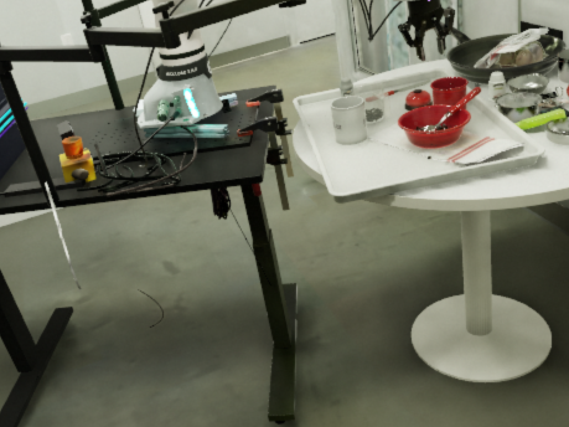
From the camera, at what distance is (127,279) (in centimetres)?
266.7

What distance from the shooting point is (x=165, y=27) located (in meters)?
1.008

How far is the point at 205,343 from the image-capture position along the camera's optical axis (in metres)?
2.242

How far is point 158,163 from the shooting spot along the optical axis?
155.0cm

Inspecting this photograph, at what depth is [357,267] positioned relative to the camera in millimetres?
2488

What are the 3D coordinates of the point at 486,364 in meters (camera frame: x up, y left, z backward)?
(-0.425, -0.569, -1.932)

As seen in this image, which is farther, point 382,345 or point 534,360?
point 382,345

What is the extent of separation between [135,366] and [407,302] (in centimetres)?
92.1

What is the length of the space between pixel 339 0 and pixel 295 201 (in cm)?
105.8

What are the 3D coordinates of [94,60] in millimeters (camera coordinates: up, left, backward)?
(269, 333, -1171)

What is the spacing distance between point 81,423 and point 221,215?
0.858 m

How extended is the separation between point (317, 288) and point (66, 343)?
35.99 inches

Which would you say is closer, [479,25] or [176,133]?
[176,133]

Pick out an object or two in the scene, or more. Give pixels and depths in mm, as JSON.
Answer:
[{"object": "white cloth", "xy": [512, 42], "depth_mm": 1842}, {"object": "steel bowl", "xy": [534, 80], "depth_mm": 1759}, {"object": "white tray", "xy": [344, 178], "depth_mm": 1501}, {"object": "white napkin", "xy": [474, 153], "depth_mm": 1482}, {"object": "red bowl", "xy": [441, 140], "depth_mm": 1515}]

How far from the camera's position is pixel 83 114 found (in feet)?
6.623

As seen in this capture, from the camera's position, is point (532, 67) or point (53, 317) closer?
point (532, 67)

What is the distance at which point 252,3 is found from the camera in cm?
105.5

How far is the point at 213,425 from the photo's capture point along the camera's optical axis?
6.280 ft
